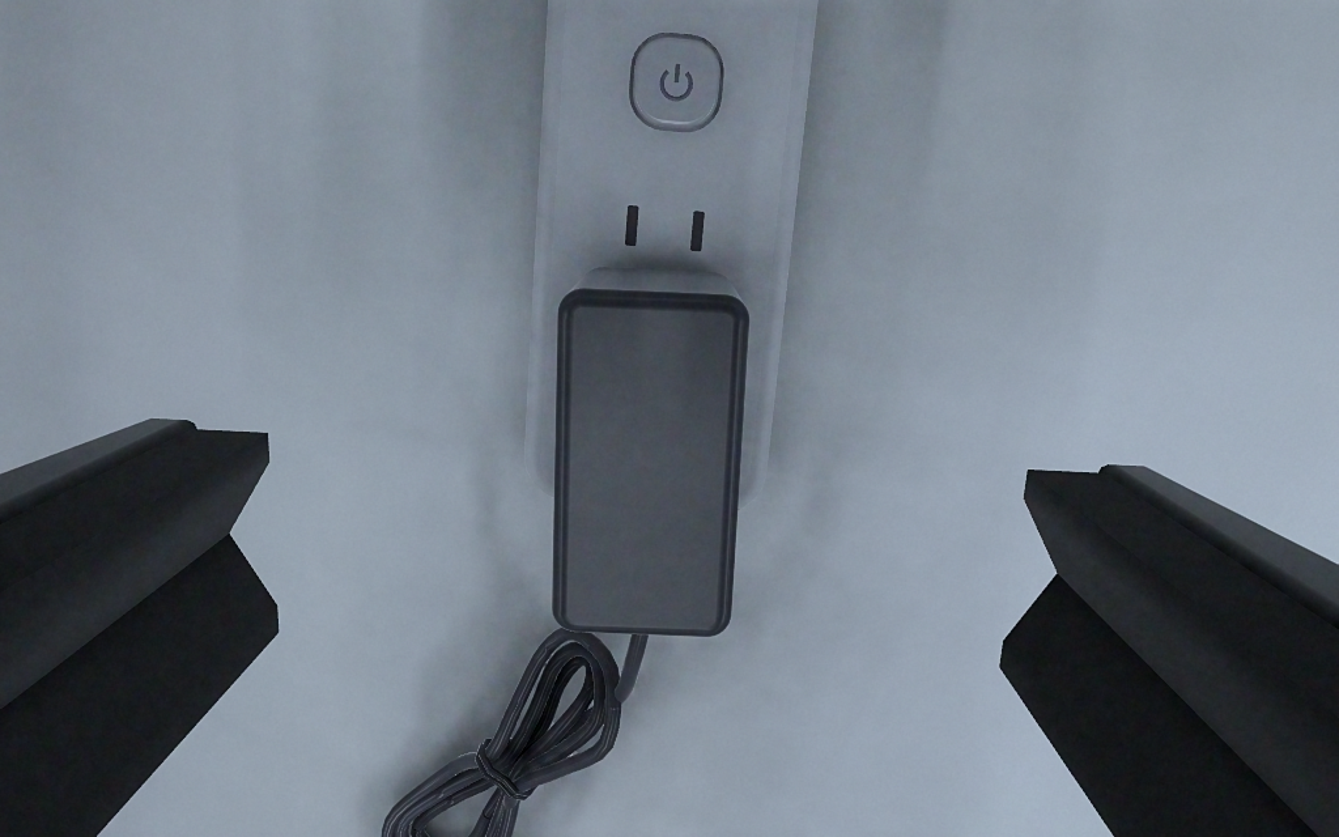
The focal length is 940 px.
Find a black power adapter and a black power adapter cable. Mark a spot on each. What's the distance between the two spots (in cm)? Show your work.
Black power adapter: at (617, 536), depth ~ 14.8 cm
Black power adapter cable: at (530, 744), depth ~ 22.8 cm
Difference across the image ~ 6.5 cm
Depth difference = 22.8 - 14.8 = 8.0 cm
Distance = sqrt(difference across the image**2 + depth difference**2) = sqrt(6.5**2 + 8.0**2) = 10.3 cm
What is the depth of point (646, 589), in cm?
15.0
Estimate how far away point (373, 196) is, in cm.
21.3
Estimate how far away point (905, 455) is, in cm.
22.6
